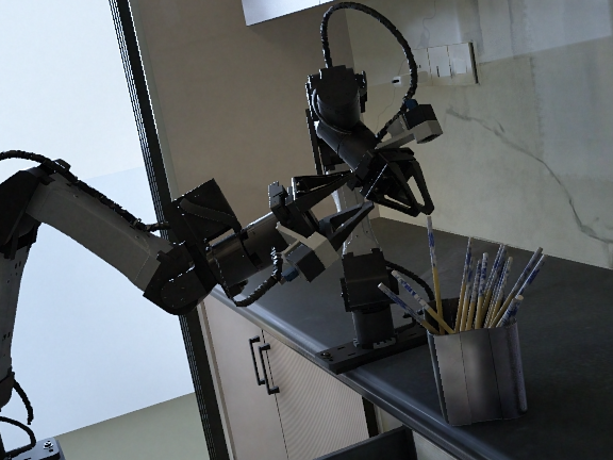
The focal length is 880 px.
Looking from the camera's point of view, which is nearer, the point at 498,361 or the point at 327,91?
the point at 498,361

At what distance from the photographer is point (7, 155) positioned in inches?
42.38

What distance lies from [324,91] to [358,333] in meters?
0.424

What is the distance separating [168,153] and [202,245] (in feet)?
4.020

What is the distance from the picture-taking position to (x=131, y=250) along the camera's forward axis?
1.070 m

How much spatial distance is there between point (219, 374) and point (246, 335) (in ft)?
1.254

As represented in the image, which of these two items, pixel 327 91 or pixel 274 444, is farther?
pixel 274 444

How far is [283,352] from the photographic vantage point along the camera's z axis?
178.8cm

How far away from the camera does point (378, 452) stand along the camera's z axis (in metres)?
1.408

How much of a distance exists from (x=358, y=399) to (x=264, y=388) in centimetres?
54.7

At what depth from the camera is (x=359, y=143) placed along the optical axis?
123.0 centimetres

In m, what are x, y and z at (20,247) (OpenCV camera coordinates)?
(-0.369, 0.023, 1.133)

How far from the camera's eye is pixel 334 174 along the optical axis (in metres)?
1.043

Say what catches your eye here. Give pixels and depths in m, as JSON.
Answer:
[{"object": "dark grey chopstick container", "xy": [479, 367], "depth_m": 1.107}]

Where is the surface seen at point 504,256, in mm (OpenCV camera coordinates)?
(276, 36, 1237)

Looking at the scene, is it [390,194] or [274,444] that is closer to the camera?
[390,194]

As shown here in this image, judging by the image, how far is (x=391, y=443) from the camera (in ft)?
4.644

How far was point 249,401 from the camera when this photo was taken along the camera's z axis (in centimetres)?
213.9
